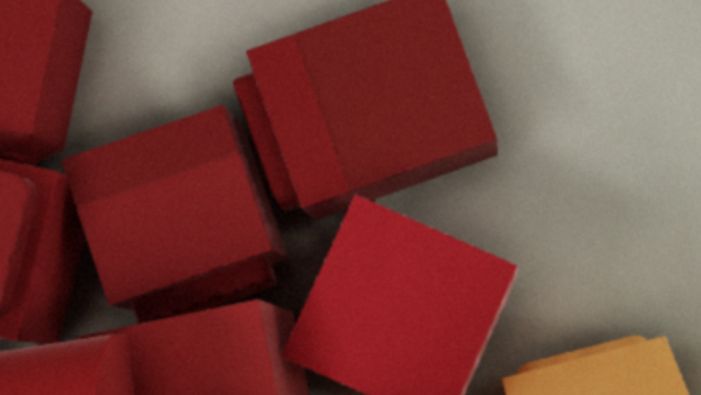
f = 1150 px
Is the red block at (x=371, y=121)'s width bigger than 0.78 in?
A: Yes
B: No
A

Need depth of the red block at (x=371, y=121) from the camera.
A: 8 in
B: 2 in
C: 17 in
D: 4 in
A

